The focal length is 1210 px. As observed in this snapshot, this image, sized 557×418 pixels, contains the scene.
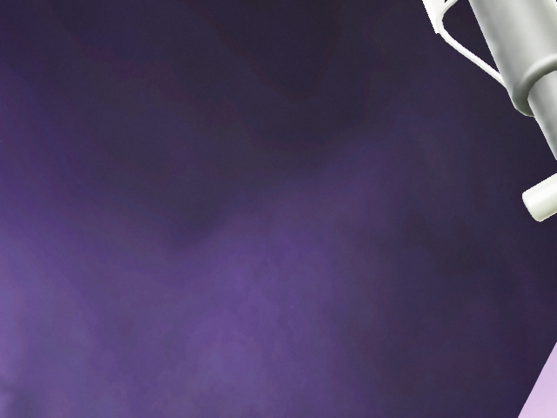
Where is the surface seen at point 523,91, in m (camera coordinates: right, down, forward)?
(0.133, -0.063, 0.654)

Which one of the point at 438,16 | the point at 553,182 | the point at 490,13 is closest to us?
the point at 553,182

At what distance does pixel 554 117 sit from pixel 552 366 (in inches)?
33.86

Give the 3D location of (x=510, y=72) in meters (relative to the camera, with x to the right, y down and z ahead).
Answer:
(0.127, -0.075, 0.660)

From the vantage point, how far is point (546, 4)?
0.67 meters

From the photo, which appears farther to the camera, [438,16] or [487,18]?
[438,16]

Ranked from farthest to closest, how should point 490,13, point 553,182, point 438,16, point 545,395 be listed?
point 545,395 → point 438,16 → point 490,13 → point 553,182

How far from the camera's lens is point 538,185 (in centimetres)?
63.7

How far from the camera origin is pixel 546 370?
1.44 meters

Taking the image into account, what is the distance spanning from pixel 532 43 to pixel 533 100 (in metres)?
0.03

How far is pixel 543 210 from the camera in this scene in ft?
2.08

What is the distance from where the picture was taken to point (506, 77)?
665 mm

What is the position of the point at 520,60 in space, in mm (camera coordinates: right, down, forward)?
(131, -80, 654)

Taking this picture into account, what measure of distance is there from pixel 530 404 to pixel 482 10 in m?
0.81

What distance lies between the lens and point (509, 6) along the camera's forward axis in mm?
676

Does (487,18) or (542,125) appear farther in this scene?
(487,18)

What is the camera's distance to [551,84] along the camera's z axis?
0.64 metres

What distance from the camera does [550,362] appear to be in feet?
4.74

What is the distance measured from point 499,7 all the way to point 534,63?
52mm

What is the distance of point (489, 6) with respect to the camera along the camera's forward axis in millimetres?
688
